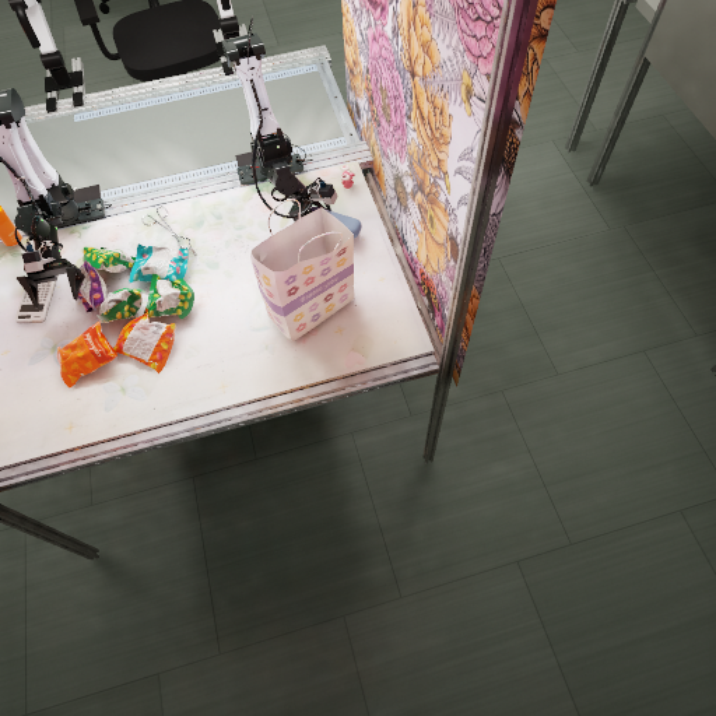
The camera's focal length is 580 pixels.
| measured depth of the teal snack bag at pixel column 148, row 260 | 1.59 m. |
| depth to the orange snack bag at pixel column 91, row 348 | 1.44 m. |
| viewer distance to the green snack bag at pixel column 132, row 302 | 1.51 m. |
